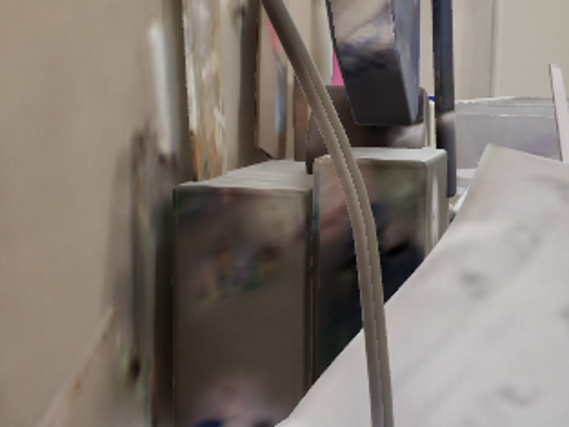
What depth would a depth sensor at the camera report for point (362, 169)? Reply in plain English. Point (362, 169) sits about 290 millimeters away.
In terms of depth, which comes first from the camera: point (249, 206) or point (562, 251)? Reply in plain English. Point (562, 251).
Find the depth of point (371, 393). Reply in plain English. Maybe 129 millimeters.
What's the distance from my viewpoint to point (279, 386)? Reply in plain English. Close to 306 millimeters.
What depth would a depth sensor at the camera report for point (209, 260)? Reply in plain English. The depth is 307 millimeters.
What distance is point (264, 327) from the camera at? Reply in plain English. 305 millimeters.
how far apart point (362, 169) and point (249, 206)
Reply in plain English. Roughly 36 millimeters in a straight line.
